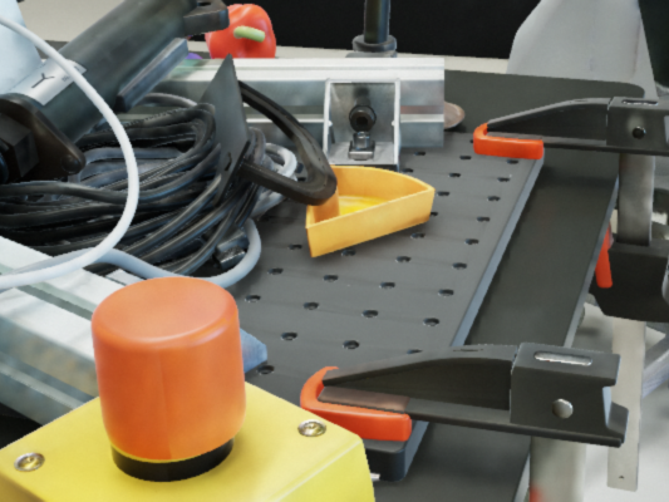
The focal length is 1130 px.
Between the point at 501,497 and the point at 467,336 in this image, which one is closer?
the point at 501,497

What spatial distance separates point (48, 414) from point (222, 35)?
409 mm

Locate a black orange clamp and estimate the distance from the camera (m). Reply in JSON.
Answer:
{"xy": [467, 387], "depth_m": 0.373}

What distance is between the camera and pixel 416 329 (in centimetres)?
44.4

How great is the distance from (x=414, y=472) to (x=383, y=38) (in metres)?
0.49

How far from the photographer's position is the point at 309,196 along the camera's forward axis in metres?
0.50

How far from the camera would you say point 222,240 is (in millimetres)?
493

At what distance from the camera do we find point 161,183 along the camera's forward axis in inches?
19.31

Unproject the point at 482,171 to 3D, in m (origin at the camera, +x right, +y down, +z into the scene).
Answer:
(0.077, -0.042, 0.590)

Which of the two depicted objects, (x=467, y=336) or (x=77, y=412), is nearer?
(x=77, y=412)

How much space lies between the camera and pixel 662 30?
114.1 cm

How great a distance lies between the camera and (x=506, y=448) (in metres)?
0.39

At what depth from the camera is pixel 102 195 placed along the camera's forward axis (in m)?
0.47

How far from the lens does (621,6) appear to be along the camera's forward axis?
1430 mm

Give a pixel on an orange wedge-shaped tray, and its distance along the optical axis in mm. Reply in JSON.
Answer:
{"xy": [359, 191], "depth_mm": 554}

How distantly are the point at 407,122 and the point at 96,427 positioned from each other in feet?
1.13

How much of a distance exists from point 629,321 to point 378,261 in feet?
0.66

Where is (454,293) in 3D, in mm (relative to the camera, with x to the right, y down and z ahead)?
(50, 18, 471)
